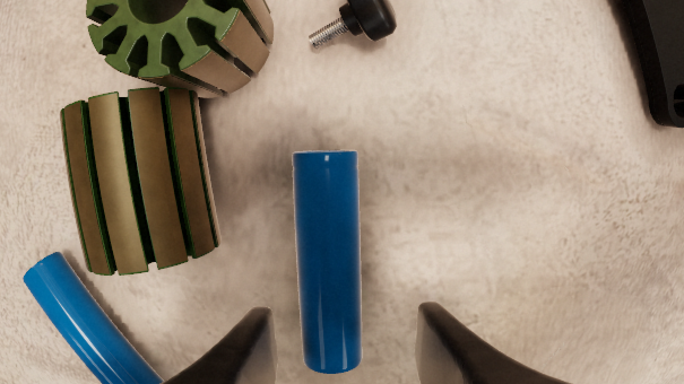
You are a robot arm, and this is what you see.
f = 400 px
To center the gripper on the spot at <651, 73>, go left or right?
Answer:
Going by the photo, right.
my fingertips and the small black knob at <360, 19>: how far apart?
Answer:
Approximately 8.9 cm.
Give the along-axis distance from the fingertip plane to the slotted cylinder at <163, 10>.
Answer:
I'd say 0.5 cm.
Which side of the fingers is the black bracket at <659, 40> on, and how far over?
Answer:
11.1 cm right.
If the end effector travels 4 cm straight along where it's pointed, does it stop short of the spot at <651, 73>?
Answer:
Nope
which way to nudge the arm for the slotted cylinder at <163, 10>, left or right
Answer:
Left, no doubt.
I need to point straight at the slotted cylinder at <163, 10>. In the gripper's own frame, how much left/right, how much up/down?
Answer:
It's 4.9 cm left and 9.2 cm up in the gripper's frame.
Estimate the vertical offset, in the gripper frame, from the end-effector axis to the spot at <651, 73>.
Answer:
The TCP, moving up or down in the gripper frame to center on the spot at <651, 73>, needs to go 7.9 cm up.
